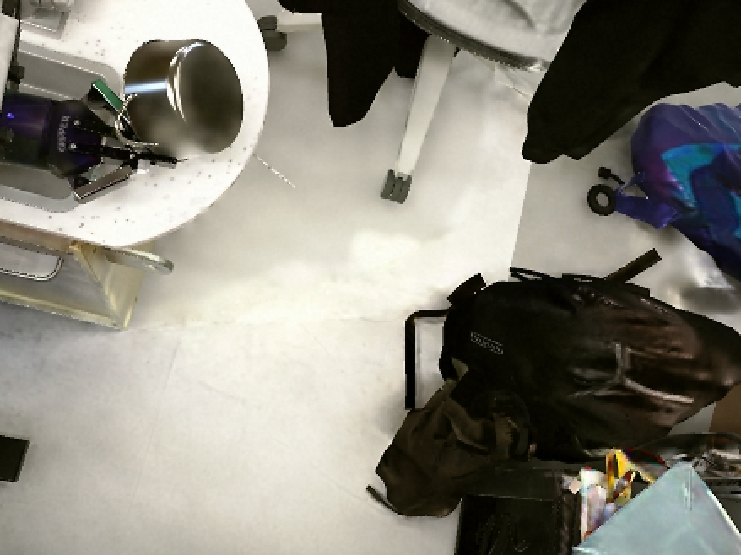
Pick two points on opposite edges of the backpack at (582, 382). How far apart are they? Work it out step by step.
Actual span ≈ 30.8 cm
Edge pixels: (568, 273), (592, 460)
Span in the image = √((592 − 568)² + (460 − 273)²) = 189 px
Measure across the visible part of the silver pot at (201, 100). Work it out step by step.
Actual span ≈ 13.0 cm
Edge pixels: (123, 100), (242, 100)
Span in the image = 242 − 123 = 119 px
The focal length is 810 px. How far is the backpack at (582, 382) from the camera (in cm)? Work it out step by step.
Depth = focal length × actual span / span in the image = 810 × 30.8 / 189 = 132.0 cm
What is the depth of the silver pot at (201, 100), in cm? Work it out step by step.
Depth = focal length × actual span / span in the image = 810 × 13.0 / 119 = 88.5 cm
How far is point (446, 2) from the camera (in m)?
1.156
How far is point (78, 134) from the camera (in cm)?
82.0
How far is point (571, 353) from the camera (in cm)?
119.7
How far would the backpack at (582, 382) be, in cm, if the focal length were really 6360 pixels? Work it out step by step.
Depth = focal length × actual span / span in the image = 6360 × 30.8 / 189 = 1036.4 cm
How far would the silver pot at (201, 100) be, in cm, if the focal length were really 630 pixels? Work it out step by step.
Depth = focal length × actual span / span in the image = 630 × 13.0 / 119 = 68.8 cm
